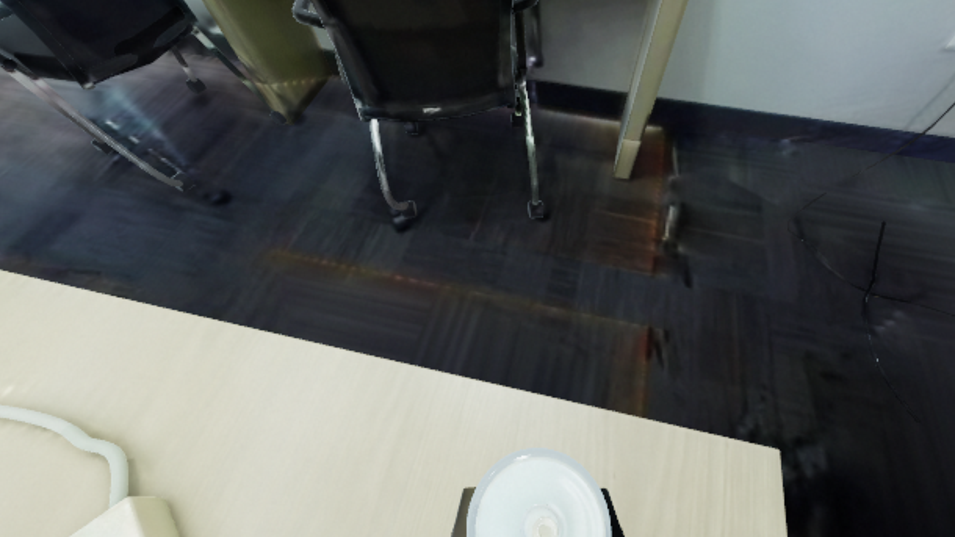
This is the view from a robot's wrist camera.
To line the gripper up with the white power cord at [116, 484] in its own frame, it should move 311 mm left and 68 mm down.
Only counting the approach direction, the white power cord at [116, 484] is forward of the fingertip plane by 120 mm.
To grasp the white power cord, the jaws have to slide left.
